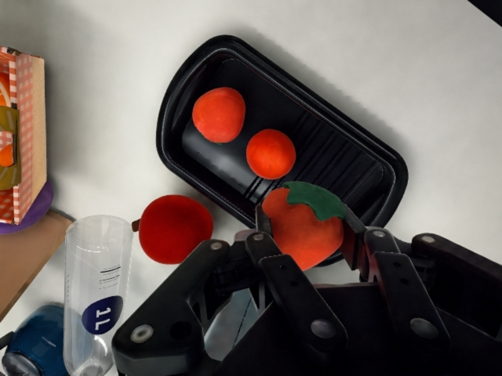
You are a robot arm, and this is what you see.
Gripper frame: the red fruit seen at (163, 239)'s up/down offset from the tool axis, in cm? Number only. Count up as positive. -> -6.8
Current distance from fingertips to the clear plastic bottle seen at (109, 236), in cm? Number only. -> 26.6
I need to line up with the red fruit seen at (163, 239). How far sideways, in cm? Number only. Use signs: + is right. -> -11.5
